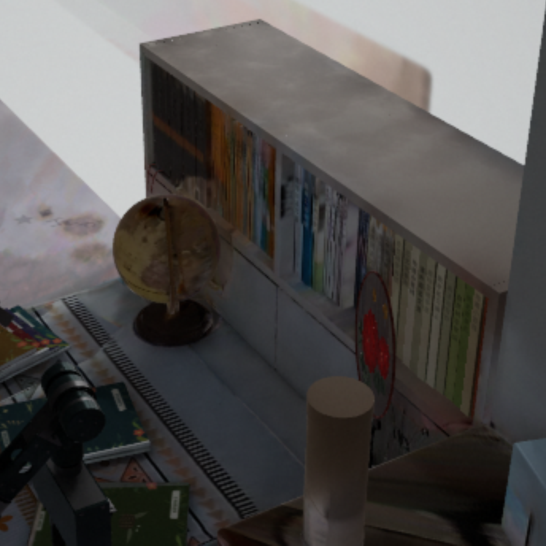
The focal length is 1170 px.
the globe seen at 165,262 actual length (feet)	0.9
the globe seen at 165,262 span across (feet)	0.6
the beige cylinder seen at 345,454 z distance from camera (feet)	4.1
